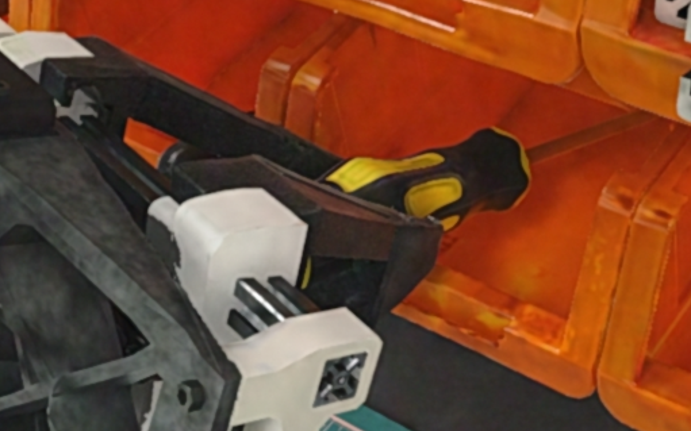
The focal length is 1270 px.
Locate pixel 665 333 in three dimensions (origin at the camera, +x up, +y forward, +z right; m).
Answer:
(-0.029, 0.304, 0.078)

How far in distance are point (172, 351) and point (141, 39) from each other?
238mm

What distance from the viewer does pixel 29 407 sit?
240 millimetres

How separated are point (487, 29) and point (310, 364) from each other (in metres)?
0.075

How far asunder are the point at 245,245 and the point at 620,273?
0.316ft

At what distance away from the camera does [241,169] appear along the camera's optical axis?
25.4cm

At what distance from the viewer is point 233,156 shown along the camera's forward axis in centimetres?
31.1

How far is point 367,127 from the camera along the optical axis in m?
0.364

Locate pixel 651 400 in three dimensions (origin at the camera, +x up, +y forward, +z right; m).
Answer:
(-0.042, 0.285, 0.070)

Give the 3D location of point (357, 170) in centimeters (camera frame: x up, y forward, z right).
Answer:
(1.1, 31.7, 0.3)

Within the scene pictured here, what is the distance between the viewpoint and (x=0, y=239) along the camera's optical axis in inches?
8.83

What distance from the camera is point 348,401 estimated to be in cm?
22.8

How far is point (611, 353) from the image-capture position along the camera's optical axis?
29.0cm

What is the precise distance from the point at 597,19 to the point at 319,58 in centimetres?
12.7

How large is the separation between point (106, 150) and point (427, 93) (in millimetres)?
134

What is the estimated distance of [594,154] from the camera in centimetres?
39.8

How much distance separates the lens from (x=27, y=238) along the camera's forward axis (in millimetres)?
228
